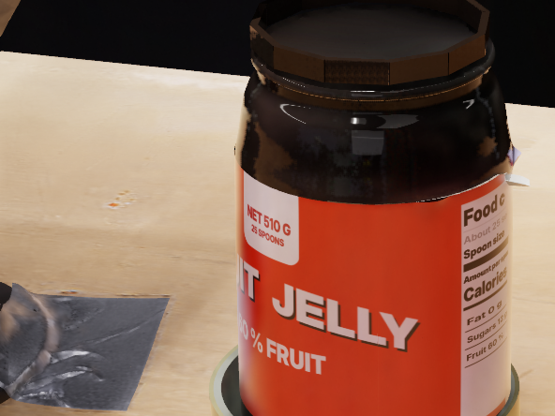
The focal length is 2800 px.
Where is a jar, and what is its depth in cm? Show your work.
Pixel: (385, 302)
Opposite edges: (235, 196), (512, 196)
Size in pixels = 512 − 235 = 277 px
True size ≈ 7.0 cm
Depth = focal length × true size ÷ size in pixels = 2800 × 7.0 ÷ 277 = 70.8 cm
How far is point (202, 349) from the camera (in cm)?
81.8
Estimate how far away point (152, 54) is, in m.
1.265
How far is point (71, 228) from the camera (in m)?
0.896
